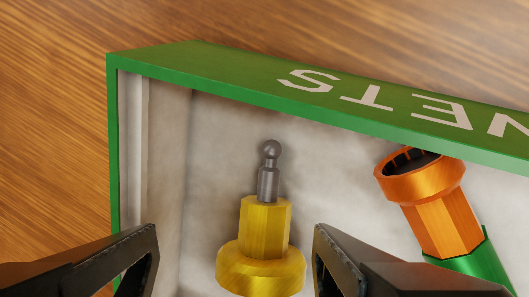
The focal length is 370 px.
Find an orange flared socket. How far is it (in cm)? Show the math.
Position in the image: (437, 227)
Endpoints: (401, 147), (473, 248)
Apparent size = √((473 - 401)² + (248 - 147)²) = 124 px
Actual size ≈ 4.1 cm
Depth = focal length · actual size / apparent size = 370 · 4.1 / 124 = 12.2 cm
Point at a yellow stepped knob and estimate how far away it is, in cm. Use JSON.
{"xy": [259, 264], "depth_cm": 14.3}
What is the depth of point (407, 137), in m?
0.090
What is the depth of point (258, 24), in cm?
15.0
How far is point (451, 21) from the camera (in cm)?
12.5
